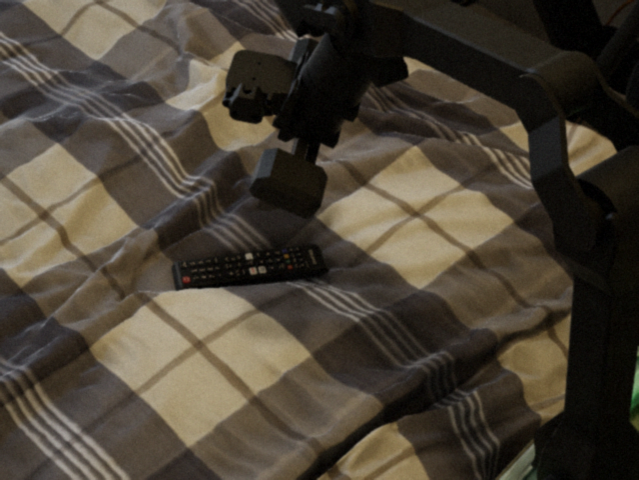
the black remote at column 251, row 265 camera depth	111 cm.
range to the point at column 100, row 364	101 cm.
nearer item, the point at column 269, row 42 vs the point at column 633, row 154	The point at column 633, row 154.
the point at column 269, row 42 to the point at column 262, row 41 straight line	1 cm.
Euclidean the point at column 633, row 154–the black remote at column 251, row 265	54 cm.
the point at column 262, row 41 depth	133 cm.
lens-to-point at column 317, row 297 distance	108 cm.
